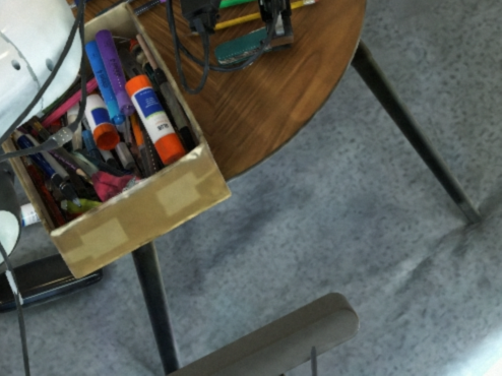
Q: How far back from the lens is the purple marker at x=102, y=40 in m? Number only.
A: 2.90
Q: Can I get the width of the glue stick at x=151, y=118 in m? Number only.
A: 0.03
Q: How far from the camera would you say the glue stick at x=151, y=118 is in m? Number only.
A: 2.82
